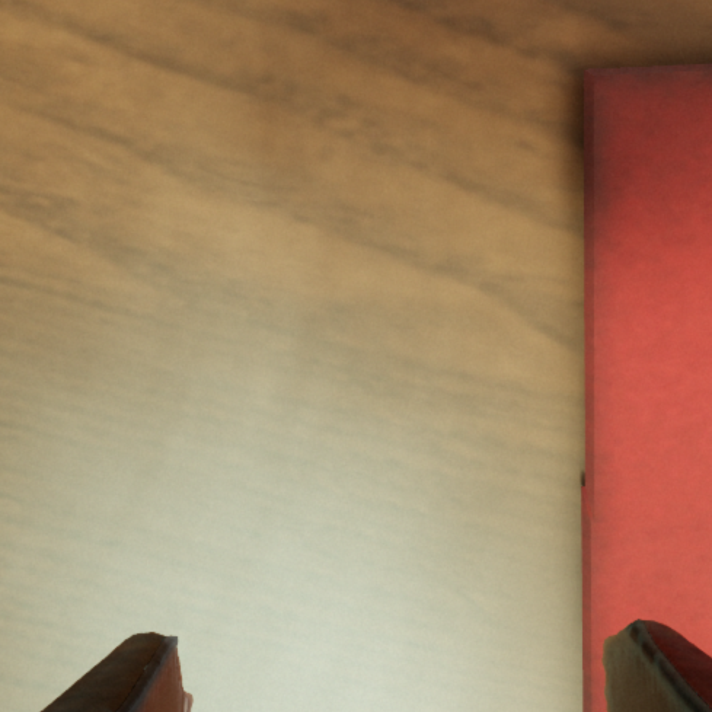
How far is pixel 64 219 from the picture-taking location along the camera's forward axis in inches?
6.26

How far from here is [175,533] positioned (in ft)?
0.56

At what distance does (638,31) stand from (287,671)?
5.02 inches

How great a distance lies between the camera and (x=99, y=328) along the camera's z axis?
163 mm

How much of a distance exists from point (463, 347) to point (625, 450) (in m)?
0.03

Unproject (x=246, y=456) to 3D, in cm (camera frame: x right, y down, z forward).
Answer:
(-1.9, 1.8, 16.7)

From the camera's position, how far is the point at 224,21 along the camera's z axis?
5.98 inches

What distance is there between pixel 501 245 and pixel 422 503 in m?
0.05

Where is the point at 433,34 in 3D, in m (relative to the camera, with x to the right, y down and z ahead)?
(0.012, -0.052, 0.151)

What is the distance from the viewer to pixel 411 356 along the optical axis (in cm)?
16.2

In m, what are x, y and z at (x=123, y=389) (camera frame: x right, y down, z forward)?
(-0.040, 0.006, 0.165)

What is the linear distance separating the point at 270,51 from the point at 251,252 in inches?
1.29

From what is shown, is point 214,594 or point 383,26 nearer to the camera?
point 383,26

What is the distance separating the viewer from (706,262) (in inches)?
6.02

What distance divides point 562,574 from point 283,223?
3.15 inches

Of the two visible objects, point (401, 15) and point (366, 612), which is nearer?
point (401, 15)

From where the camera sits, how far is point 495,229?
158mm

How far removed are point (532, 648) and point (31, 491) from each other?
3.73 inches

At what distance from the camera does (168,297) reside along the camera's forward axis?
0.529ft

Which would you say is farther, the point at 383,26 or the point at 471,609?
the point at 471,609

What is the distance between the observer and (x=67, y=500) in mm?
169
